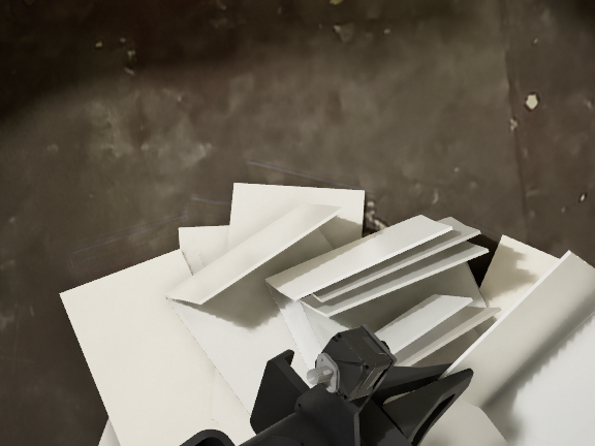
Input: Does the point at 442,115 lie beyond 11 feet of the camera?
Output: No.
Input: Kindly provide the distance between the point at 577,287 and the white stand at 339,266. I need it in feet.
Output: Roughly 0.6 feet.
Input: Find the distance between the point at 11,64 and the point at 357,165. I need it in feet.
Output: Roughly 0.8 feet.
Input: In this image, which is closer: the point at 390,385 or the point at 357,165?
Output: The point at 390,385.
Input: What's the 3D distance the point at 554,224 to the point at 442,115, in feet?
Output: Roughly 0.3 feet.
